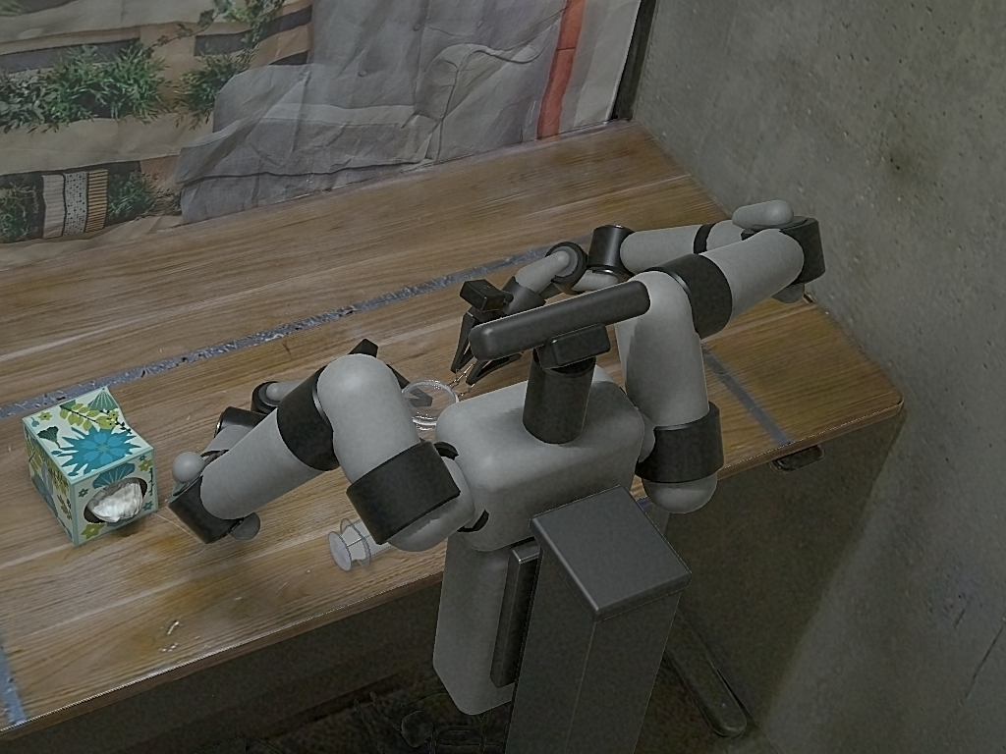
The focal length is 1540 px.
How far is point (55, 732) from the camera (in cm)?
265.0
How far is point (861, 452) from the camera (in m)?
2.332
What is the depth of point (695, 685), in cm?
282.1
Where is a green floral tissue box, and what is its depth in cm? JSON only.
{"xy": [98, 453], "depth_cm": 181.4}
